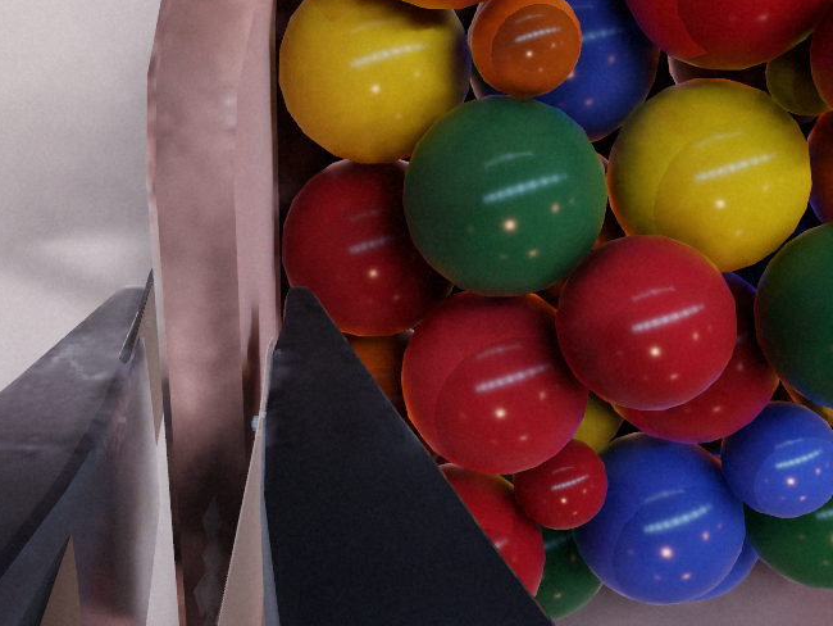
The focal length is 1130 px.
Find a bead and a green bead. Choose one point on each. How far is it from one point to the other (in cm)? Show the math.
Bead: at (619, 316), depth ≈ 8.8 cm
Green bead: at (476, 167), depth ≈ 9.0 cm
Offset in the image plane ≈ 1.6 cm
Depth offset = 9.0 − 8.8 = 0.2 cm
Straight-line distance = √(offset in the image plane² + depth offset²) = √(1.6² + 0.2²) = 1.6 cm
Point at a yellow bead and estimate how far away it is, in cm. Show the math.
Location: (682, 153)
Edges: (618, 132), (807, 207)
Size in pixels = √((807 − 618)² + (207 − 132)²) = 203 px
Physical size ≈ 1.7 cm
Distance = focal length × physical size ÷ size in pixels = 1130 × 1.7 ÷ 203 = 9.5 cm
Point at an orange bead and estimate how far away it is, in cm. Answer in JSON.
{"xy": [515, 36], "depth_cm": 8.9}
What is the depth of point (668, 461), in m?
0.111
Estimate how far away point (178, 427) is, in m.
0.072
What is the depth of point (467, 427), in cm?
9.8
